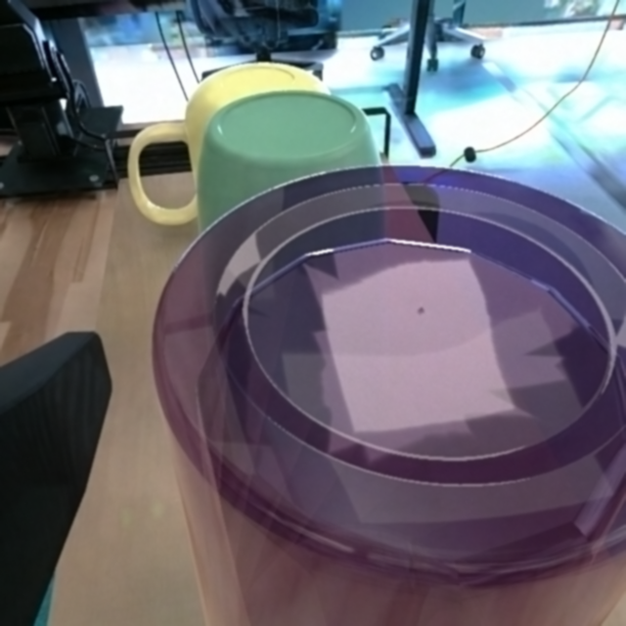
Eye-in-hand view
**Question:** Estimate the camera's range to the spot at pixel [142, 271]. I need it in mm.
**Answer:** It's roughly 312 mm from the lens.

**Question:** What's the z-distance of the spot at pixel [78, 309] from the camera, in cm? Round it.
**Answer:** Its depth is about 51 cm.

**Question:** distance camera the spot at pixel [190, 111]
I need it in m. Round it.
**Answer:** 0.28 m, roughly.

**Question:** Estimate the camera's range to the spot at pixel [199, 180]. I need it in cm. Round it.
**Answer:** 18 cm from the camera.

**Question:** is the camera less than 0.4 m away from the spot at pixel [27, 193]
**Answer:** nope

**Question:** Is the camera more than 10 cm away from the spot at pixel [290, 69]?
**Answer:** yep

